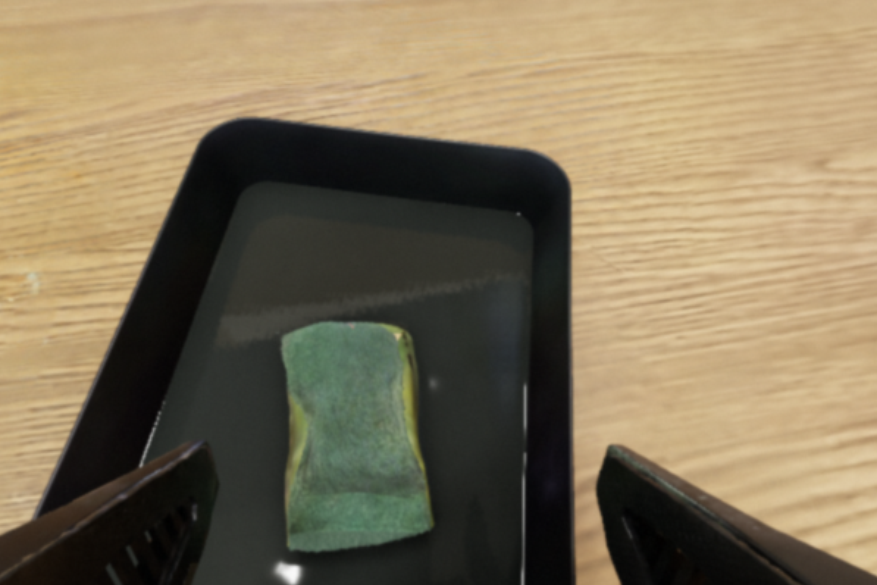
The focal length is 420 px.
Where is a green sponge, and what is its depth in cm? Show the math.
Pixel: (335, 368)
Endpoints: (340, 322), (362, 546)
Span in the image = √((362 − 340)² + (546 − 322)²) = 225 px
Real span ≈ 9.0 cm
Distance = focal length × real span ÷ span in the image = 420 × 9.0 ÷ 225 = 16.8 cm
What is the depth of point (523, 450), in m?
0.190
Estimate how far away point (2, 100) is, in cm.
27.4
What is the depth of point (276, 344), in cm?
20.6
